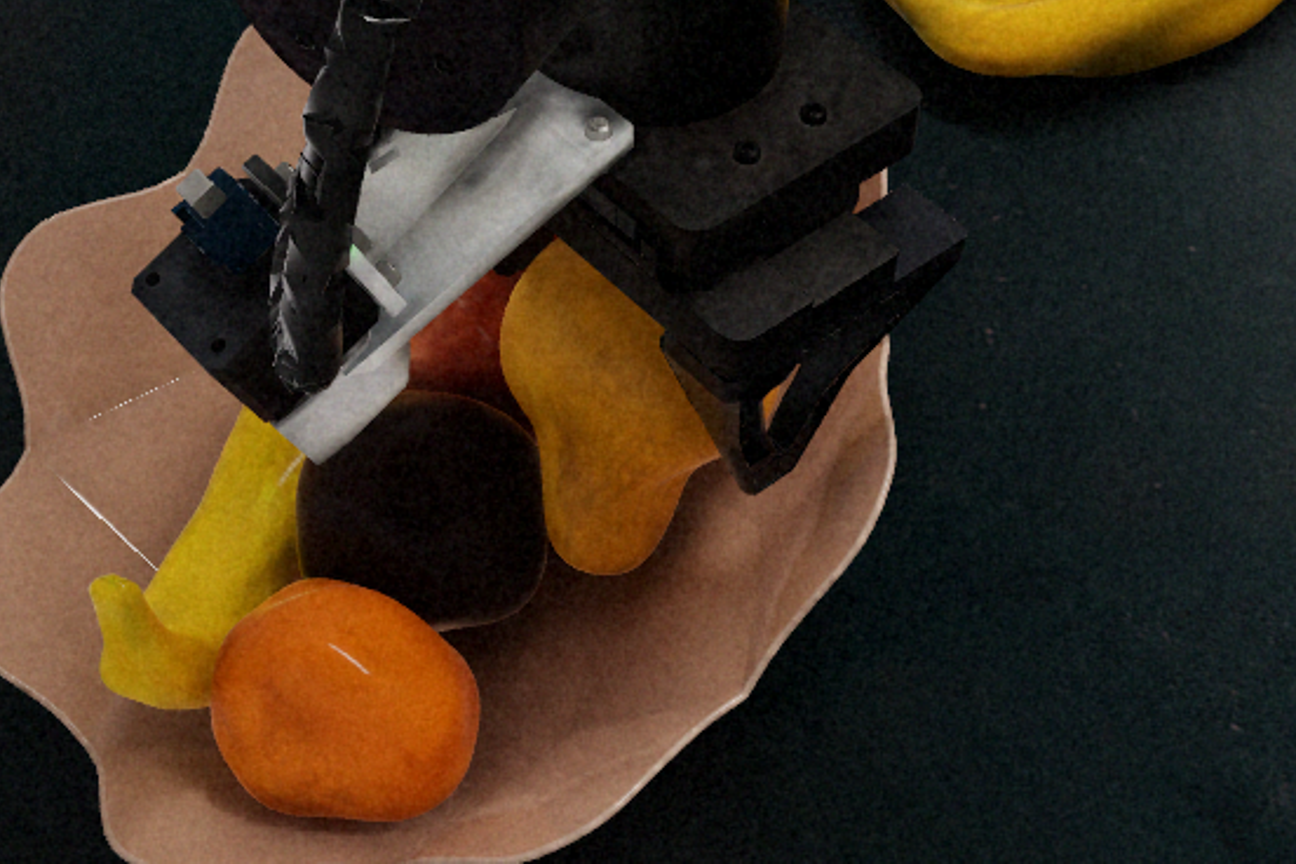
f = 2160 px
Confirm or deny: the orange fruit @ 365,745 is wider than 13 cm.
No
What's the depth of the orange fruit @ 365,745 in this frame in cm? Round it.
47 cm
